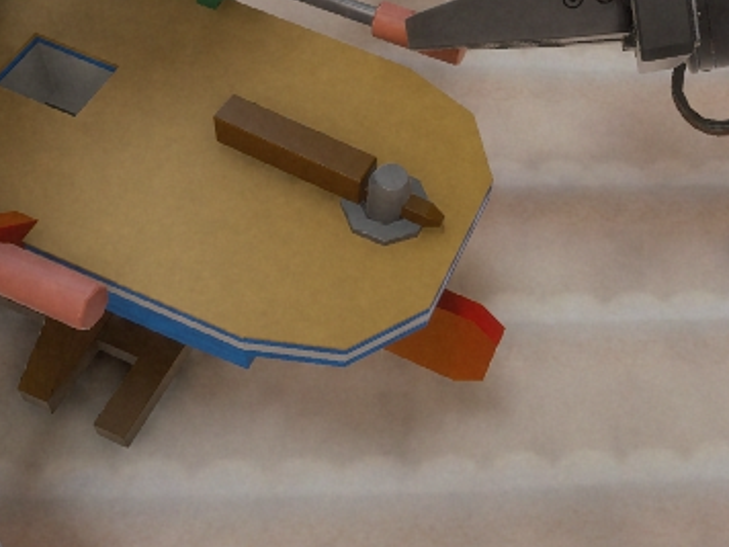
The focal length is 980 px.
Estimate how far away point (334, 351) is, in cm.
27.6
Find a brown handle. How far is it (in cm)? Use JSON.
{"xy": [261, 123], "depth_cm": 29.6}
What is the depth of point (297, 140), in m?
0.294
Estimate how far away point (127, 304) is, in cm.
28.7
